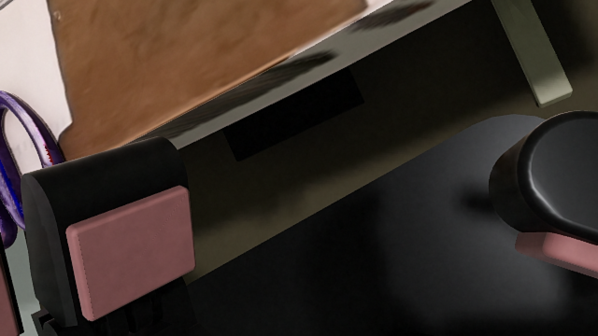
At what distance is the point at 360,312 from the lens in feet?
1.80

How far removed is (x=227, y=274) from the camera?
619mm

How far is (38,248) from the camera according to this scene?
95mm

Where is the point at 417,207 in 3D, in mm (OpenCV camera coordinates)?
(121, 41, 527)

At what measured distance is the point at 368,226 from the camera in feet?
1.80

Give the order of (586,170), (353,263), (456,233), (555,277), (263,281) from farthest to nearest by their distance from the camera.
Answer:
1. (263,281)
2. (353,263)
3. (456,233)
4. (555,277)
5. (586,170)

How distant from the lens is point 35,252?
97 mm

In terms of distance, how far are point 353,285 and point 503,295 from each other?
14.9cm

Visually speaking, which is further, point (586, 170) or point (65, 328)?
point (65, 328)

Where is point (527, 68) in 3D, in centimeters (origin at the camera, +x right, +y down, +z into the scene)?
(36.3, -15.8, 82.1)

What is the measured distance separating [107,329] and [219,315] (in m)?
0.54

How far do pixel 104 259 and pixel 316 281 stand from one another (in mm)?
496

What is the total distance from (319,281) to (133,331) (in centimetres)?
46.9

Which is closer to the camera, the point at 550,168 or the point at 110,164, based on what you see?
the point at 550,168

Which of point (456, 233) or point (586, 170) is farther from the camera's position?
point (456, 233)

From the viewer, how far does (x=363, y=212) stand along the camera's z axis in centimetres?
55.1

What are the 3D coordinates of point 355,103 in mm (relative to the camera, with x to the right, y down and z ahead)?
(100, -115, 913)

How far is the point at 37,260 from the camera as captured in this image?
97mm

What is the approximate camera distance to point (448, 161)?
0.52m

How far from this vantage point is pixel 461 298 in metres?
0.51

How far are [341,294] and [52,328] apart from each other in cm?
48.0

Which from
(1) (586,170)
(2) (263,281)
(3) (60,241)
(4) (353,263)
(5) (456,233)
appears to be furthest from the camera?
(2) (263,281)
